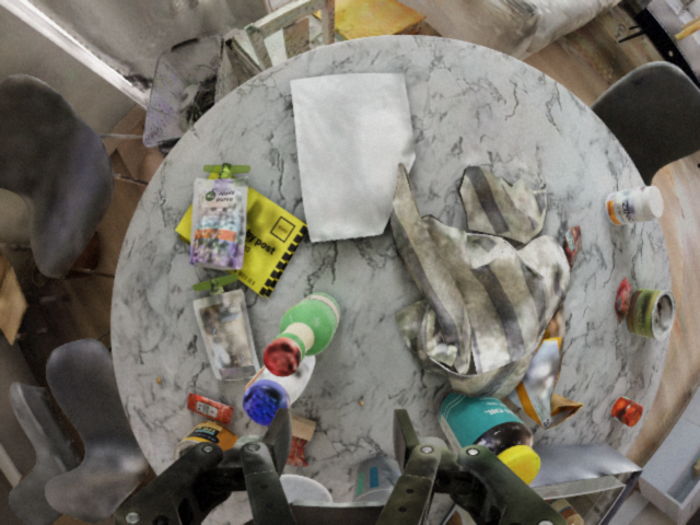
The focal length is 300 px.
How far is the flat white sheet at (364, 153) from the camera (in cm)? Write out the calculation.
Actual span ≈ 14.1 cm
Endpoints: (298, 161), (414, 148)
Span in the image = sqrt((414 - 298)^2 + (161 - 148)^2) = 117 px
Depth = focal length * actual span / span in the image = 300 * 14.1 / 117 = 36.2 cm
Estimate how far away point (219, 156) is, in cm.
36.2
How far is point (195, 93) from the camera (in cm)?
100.6
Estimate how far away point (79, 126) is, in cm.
65.5
